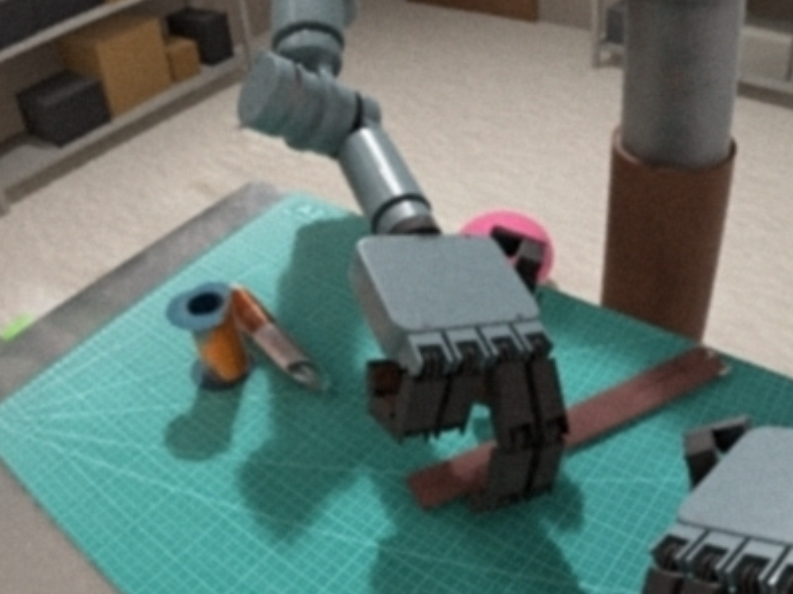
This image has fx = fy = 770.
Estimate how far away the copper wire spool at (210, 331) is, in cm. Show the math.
Actual size: about 9.0 cm
Edge pixels: (193, 289), (233, 388)
Size in the image = sqrt((233 - 193)^2 + (388 - 289)^2) = 107 px
Depth = focal length * actual size / size in the image = 770 * 9.0 / 107 = 64.8 cm
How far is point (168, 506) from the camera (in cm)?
52.5
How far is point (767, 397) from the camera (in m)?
0.561
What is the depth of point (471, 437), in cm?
56.5
